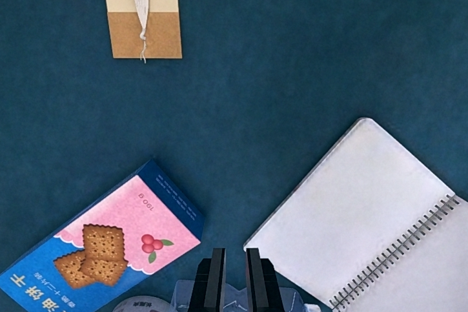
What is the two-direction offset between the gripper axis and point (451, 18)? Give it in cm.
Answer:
right: 21.5cm; up: 15.7cm
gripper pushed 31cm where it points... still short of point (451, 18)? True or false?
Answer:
false
